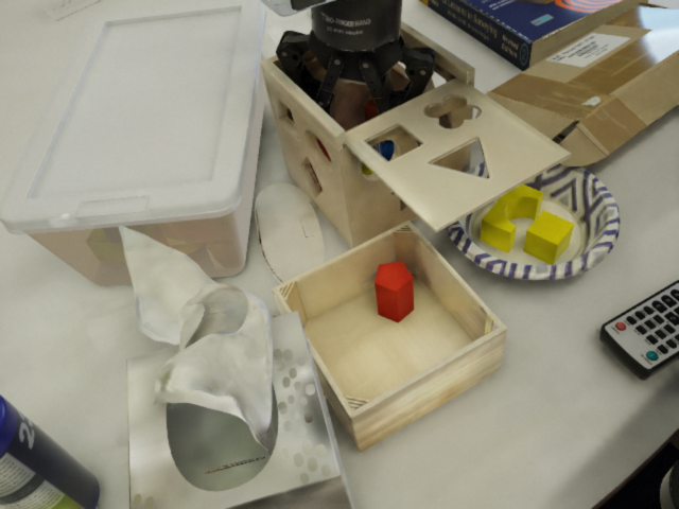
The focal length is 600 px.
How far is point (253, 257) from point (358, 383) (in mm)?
177

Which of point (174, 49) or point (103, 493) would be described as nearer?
point (103, 493)

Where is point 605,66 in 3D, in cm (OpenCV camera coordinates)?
(27.2, -19.2, 61.6)

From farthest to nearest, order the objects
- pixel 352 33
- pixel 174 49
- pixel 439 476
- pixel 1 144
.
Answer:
pixel 1 144
pixel 174 49
pixel 352 33
pixel 439 476

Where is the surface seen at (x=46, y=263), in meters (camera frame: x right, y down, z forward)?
(-0.302, 0.009, 0.620)

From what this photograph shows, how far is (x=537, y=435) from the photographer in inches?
17.57

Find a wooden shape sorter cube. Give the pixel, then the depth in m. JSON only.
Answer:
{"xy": [448, 133], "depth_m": 0.478}

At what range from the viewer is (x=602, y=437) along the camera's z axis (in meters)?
0.44

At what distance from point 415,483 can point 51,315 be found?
0.37 meters

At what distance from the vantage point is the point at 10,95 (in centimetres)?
83.6

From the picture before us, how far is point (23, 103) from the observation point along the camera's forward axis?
82.0cm

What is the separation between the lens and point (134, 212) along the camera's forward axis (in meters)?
0.47

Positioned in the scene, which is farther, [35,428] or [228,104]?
[228,104]

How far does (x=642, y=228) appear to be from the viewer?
55.8cm

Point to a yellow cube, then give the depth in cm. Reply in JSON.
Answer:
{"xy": [545, 247], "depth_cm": 52.9}

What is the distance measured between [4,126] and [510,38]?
25.76 inches

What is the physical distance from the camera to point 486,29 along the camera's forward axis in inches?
29.95

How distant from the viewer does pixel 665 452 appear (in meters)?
1.15

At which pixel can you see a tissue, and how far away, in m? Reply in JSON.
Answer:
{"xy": [236, 322], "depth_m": 0.346}

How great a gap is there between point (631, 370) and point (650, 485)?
0.82 meters
